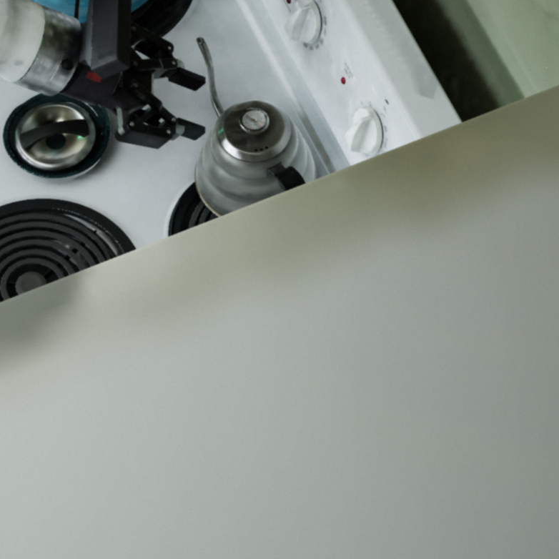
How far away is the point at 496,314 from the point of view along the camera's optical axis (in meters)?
1.524

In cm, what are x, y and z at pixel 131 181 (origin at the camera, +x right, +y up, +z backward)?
(-17.5, 11.6, -247.3)

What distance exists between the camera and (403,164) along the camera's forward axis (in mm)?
1584

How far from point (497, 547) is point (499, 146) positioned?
32.3 cm

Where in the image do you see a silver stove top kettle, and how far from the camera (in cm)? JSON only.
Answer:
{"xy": [216, 180], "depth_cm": 239.7}

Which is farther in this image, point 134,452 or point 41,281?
point 41,281

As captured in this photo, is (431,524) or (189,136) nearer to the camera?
(431,524)

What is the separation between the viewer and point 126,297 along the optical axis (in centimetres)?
153.1

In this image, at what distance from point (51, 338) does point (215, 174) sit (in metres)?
0.896

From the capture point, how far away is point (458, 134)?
1.596 meters

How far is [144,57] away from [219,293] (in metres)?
1.068

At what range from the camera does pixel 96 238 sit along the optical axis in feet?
7.959

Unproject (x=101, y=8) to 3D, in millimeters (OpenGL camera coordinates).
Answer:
(-185, 283, -2190)

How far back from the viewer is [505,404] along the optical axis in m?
1.490

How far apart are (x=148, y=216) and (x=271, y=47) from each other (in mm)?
276

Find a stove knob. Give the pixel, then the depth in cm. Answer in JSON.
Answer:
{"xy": [372, 126], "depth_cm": 227.4}

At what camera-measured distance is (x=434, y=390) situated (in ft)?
4.906

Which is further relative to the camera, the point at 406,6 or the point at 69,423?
the point at 406,6

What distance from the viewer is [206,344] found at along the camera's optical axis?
1513 millimetres
